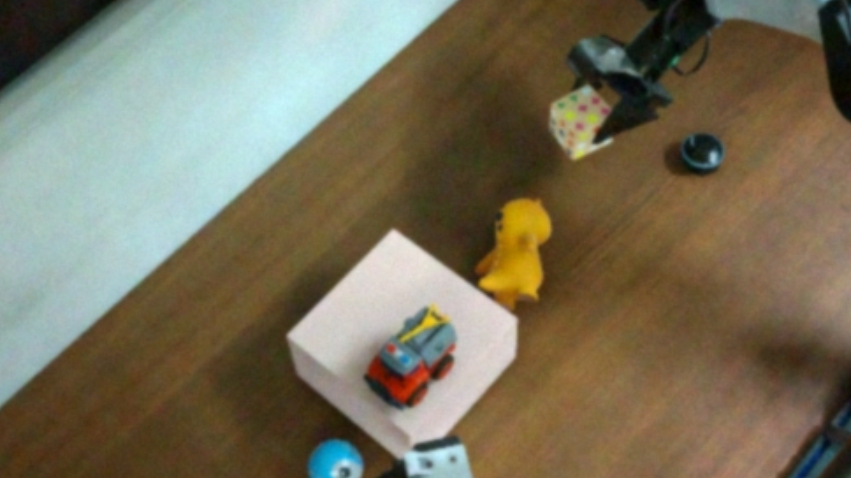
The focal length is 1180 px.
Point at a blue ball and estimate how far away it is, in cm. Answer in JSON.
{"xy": [341, 464], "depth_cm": 128.9}
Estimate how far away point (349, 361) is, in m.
1.303
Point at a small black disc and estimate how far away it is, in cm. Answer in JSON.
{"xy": [702, 160], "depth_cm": 148.7}
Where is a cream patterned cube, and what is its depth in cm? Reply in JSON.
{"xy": [570, 120], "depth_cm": 142.2}
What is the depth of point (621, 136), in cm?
155.2
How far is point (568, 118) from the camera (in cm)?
142.3
